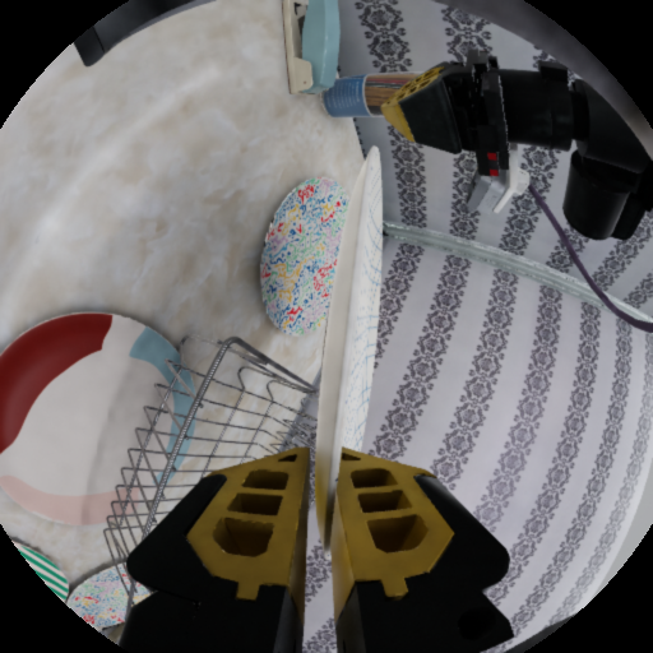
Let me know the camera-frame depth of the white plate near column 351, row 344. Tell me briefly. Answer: 2.0 inches, roughly.
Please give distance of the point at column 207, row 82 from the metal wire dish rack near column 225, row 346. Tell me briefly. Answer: Straight line: 9.6 inches.
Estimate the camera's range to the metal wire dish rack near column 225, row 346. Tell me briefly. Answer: Roughly 6.1 inches.
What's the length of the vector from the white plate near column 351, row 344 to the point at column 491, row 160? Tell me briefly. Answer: Straight line: 6.4 inches.
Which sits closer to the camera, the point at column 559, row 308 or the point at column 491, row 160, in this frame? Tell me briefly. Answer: Pretty sure it's the point at column 491, row 160.
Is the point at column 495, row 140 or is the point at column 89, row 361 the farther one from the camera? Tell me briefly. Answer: The point at column 89, row 361 is deeper.
